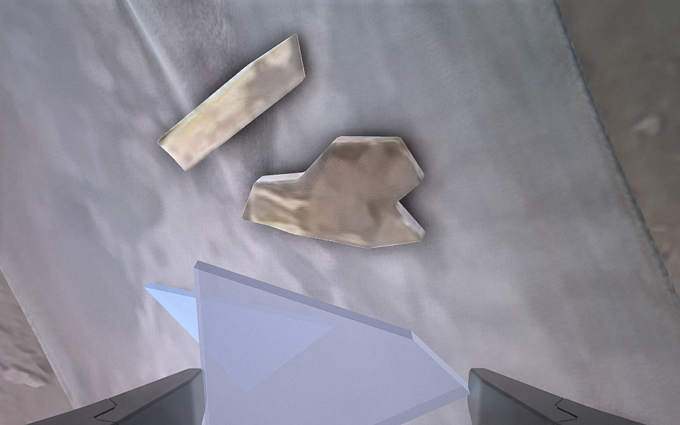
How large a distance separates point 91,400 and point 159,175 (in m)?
0.11

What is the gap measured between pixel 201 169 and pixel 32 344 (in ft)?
0.74

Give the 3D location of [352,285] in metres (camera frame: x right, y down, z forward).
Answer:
(0.004, 0.025, 0.231)

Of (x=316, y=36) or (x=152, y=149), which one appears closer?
(x=316, y=36)

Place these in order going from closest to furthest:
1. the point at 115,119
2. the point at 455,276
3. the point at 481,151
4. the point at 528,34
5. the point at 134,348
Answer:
the point at 528,34 → the point at 481,151 → the point at 455,276 → the point at 115,119 → the point at 134,348

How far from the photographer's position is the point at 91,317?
271mm

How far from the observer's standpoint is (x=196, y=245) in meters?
0.25

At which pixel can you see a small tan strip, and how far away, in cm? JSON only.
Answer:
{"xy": [232, 105], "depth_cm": 20.8}

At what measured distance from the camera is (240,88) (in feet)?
0.68

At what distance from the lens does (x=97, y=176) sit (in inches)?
9.76

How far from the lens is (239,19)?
20.8 centimetres

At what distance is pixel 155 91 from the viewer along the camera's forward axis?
0.23 m

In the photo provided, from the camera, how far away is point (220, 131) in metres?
0.21

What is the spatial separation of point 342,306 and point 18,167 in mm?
132

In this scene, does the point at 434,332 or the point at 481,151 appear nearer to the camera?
the point at 481,151

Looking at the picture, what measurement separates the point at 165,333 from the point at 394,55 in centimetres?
14.5

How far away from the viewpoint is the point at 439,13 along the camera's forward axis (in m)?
0.18

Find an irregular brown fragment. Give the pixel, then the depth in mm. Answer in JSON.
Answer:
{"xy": [351, 172], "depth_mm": 204}

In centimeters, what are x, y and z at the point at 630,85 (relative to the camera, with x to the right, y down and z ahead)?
(10.4, -4.5, 24.2)
